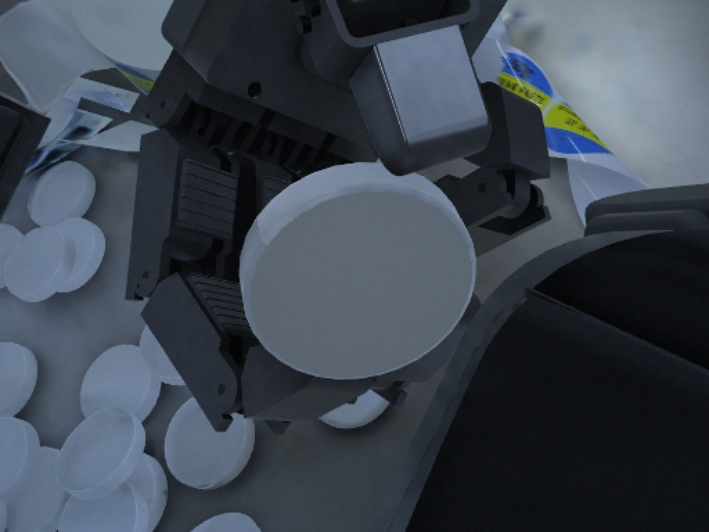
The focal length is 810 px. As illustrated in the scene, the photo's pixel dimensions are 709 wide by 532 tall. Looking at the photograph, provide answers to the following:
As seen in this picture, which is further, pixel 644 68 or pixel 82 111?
pixel 82 111

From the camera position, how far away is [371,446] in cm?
40.8

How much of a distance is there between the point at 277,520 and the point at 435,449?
1.365ft

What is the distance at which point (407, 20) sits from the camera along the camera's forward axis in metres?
0.163

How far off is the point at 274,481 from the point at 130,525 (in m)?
0.083

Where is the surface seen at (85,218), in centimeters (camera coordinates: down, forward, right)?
(-3.3, 56.7, -18.7)

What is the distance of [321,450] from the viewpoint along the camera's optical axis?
16.48 inches

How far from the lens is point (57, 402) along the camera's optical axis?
50.7cm

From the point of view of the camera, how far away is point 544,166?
249 mm

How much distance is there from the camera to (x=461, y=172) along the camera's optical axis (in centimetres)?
45.4

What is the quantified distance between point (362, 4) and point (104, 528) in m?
0.366

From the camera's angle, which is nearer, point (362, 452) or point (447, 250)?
point (447, 250)

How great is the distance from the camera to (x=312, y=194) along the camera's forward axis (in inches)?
6.42

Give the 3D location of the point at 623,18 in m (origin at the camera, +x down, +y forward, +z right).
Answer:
(-0.137, 0.453, 0.150)

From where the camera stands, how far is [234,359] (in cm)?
22.5

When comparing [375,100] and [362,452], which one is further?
[362,452]

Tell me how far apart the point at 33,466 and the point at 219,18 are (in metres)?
0.341

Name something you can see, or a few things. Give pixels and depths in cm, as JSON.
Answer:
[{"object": "round lid", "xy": [107, 456], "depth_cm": 44.9}, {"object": "bare lid", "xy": [375, 279], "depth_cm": 17.5}]
